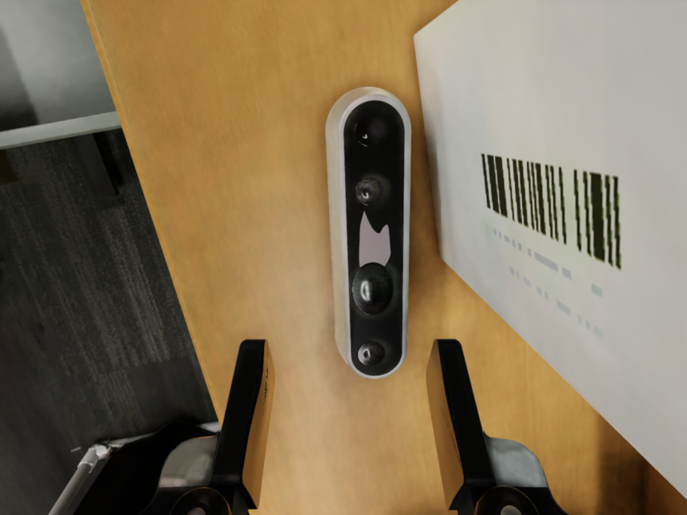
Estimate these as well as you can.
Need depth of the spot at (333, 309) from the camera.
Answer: I'd estimate 15.1 cm.
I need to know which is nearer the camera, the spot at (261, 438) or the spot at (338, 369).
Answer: Going with the spot at (261, 438).
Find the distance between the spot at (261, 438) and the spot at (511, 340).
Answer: Approximately 10.4 cm.
